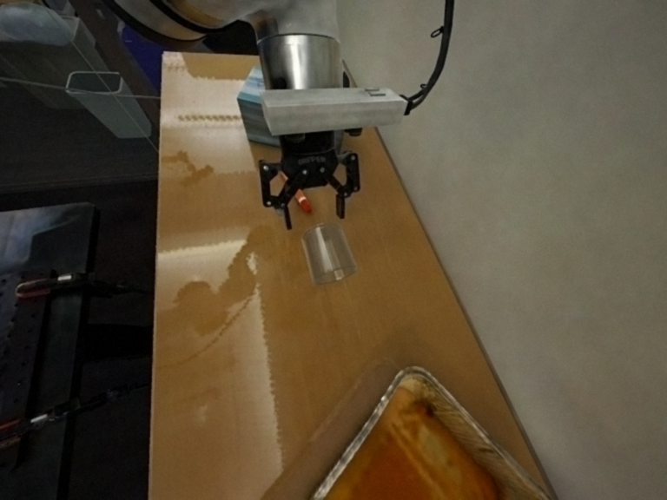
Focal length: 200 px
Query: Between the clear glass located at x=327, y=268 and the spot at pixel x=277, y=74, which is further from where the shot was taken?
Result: the clear glass located at x=327, y=268
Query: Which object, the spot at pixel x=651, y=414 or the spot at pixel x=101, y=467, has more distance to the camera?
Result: the spot at pixel x=101, y=467
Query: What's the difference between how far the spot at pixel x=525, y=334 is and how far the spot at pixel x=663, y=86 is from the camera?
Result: approx. 14.5 centimetres
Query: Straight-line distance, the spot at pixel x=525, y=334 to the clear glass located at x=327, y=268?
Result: approx. 33.8 centimetres
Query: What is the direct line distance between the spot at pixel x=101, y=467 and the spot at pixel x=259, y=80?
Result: approx. 147.1 centimetres
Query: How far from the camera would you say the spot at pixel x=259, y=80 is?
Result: approx. 42.1 centimetres
